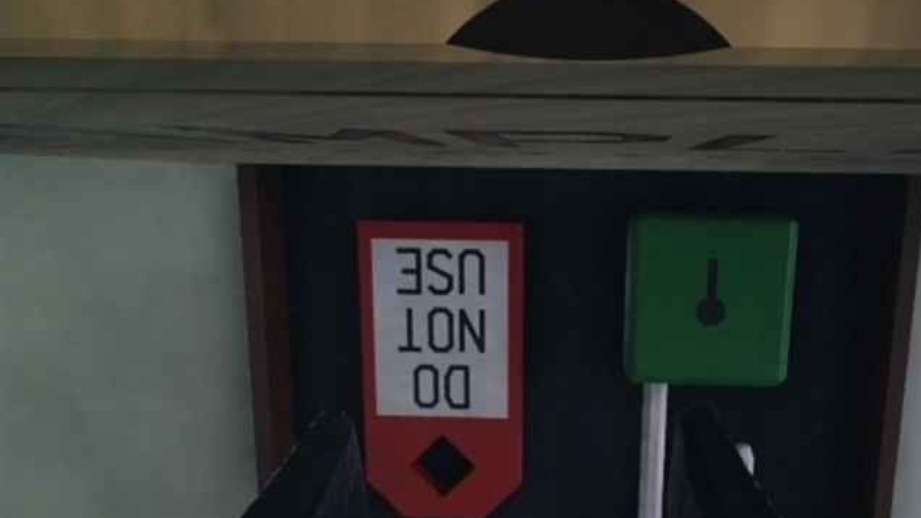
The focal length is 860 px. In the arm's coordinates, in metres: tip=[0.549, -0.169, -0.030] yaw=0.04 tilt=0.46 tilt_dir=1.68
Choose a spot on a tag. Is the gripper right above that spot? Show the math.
Tag: pixel (439, 269)
Where the gripper would land: (535, 374)
Offset right in the image ≈ -0.021 m
Offset up in the image ≈ 0.025 m
Image right, in the arm's axes = (cos(yaw), sin(yaw)) = (cos(0.04), sin(0.04)) = (0.999, 0.040)
Image up, in the arm's axes = (-sin(yaw), cos(yaw)) = (-0.040, 0.999)
Move = offset right · image right + offset up · image up = -0.021 · (0.999, 0.040) + 0.025 · (-0.040, 0.999) = (-0.022, 0.024) m
Target = tip + move = (0.549, -0.169) + (-0.022, 0.024) = (0.527, -0.145) m
Distance to move = √((-0.022)² + 0.024²) = 0.033 m
Lined up (within 0.02 m)? 0.033 ≥ 0.02, so no
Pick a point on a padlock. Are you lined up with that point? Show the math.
Padlock: pixel (720, 316)
Where the gripper would land: (535, 374)
Offset right in the image ≈ 0.040 m
Offset up in the image ≈ 0.016 m
Image right, in the arm's axes = (cos(yaw), sin(yaw)) = (cos(0.04), sin(0.04)) = (0.999, 0.040)
Image up, in the arm's axes = (-sin(yaw), cos(yaw)) = (-0.040, 0.999)
Move = offset right · image right + offset up · image up = 0.040 · (0.999, 0.040) + 0.016 · (-0.040, 0.999) = (0.039, 0.018) m
Target = tip + move = (0.549, -0.169) + (0.039, 0.018) = (0.588, -0.151) m
Distance to move = √(0.039² + 0.018²) = 0.043 m
Lined up (within 0.02 m)? 0.043 ≥ 0.02, so no
